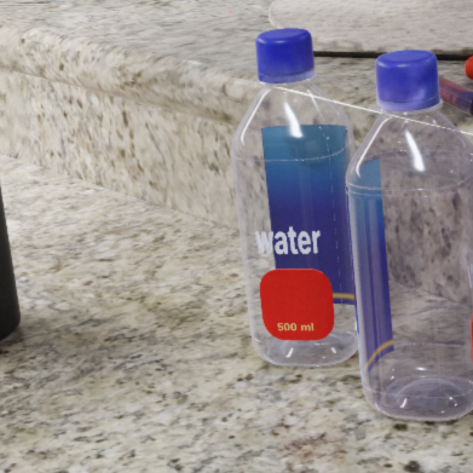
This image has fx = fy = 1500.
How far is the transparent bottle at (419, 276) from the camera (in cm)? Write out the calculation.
True span ≈ 15.4 cm
Edge pixels: (409, 111), (428, 420)
Span in pixels = √((428 − 409)² + (420 − 111)²) = 310 px
Depth = focal length × true span / span in pixels = 1500 × 15.4 / 310 = 74.5 cm
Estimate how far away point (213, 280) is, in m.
0.959
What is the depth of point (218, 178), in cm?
104.8
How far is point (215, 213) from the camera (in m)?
1.061
